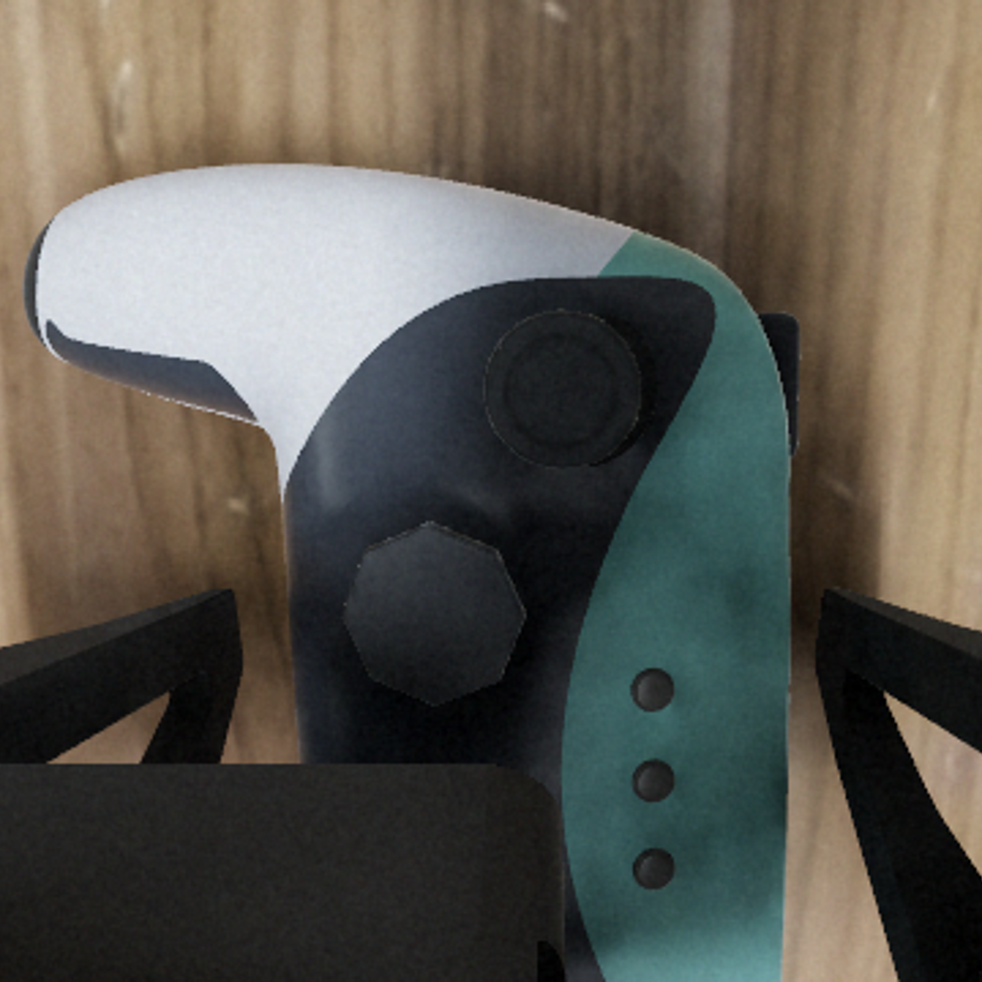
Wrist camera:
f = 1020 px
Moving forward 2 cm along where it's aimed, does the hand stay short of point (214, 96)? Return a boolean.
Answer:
True
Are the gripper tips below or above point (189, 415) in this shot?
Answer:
The gripper tips appear below point (189, 415) in the shot.
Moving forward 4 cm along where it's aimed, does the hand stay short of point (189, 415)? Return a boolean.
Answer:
False
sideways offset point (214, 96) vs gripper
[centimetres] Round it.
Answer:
Roughly 5 cm to the left.
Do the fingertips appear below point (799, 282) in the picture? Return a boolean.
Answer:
True.
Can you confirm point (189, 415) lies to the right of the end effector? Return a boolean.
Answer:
False
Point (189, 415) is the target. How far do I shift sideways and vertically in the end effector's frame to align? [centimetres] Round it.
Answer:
Go 6 cm to the left and 3 cm up.
